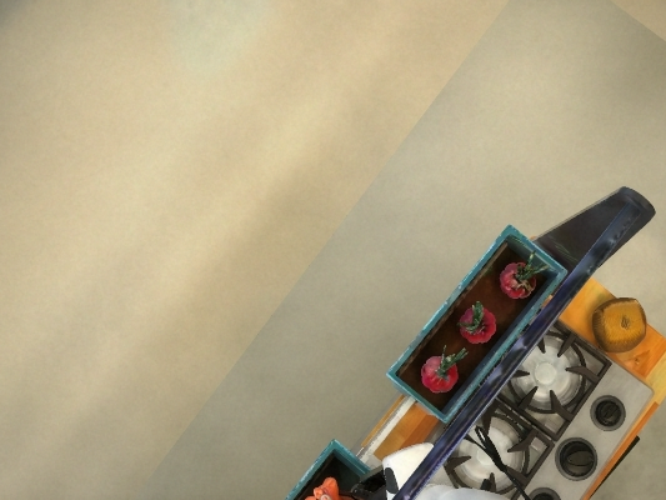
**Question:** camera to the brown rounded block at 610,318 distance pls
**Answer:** approximately 226cm

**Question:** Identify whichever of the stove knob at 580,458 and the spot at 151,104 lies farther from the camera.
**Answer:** the spot at 151,104

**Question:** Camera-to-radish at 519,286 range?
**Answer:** approximately 213cm

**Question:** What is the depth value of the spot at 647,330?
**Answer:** approximately 232cm

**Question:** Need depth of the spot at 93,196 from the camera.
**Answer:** approximately 285cm

